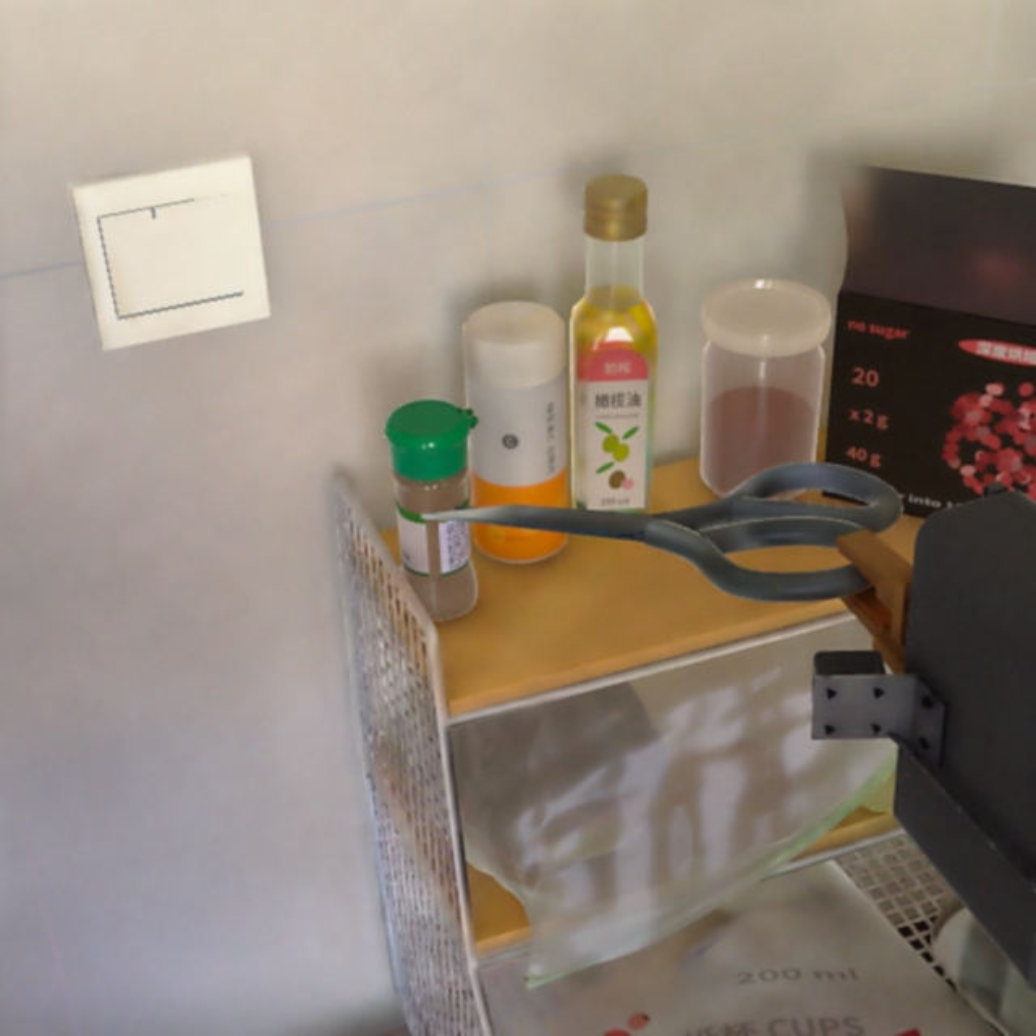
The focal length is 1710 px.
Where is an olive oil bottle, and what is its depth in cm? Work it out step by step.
Position in the image: (624, 434)
Edges: (569, 375), (656, 375)
Size in the image = 656 - 569 = 87 px
Physical size ~ 4.5 cm
Depth = focal length * physical size / size in the image = 1710 * 4.5 / 87 = 88.4 cm
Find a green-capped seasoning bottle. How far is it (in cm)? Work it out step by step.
Position in the image: (436, 444)
Edges: (388, 440), (467, 440)
Size in the image = 467 - 388 = 79 px
Physical size ~ 3.8 cm
Depth = focal length * physical size / size in the image = 1710 * 3.8 / 79 = 82.3 cm
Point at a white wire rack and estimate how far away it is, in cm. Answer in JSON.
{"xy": [656, 619], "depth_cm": 86.8}
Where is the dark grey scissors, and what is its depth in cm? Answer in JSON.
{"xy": [706, 530], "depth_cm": 67.6}
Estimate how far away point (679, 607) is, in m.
0.88
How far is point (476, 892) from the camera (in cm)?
90.9
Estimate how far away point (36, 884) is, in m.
1.00
